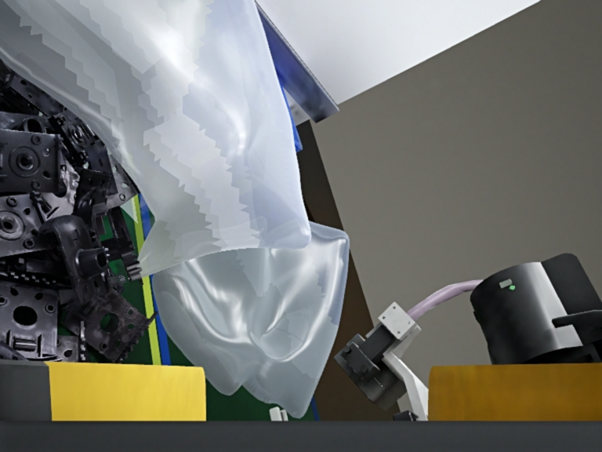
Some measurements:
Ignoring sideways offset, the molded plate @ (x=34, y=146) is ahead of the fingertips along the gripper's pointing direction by three hundred three millimetres.
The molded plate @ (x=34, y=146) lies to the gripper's left.
